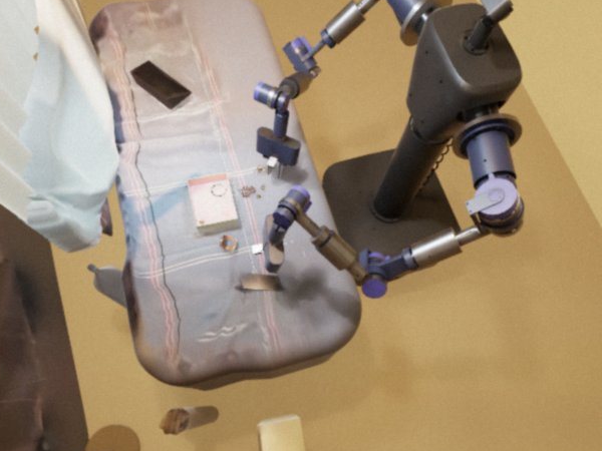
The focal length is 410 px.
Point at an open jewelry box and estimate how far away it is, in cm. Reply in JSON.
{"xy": [223, 208], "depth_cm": 153.2}
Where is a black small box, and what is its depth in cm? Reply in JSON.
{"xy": [146, 80], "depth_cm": 161.0}
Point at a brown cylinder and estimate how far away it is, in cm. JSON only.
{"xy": [178, 418], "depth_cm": 132.3}
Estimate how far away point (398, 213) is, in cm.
185.7
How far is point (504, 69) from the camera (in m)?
1.044
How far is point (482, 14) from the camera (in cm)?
109.9
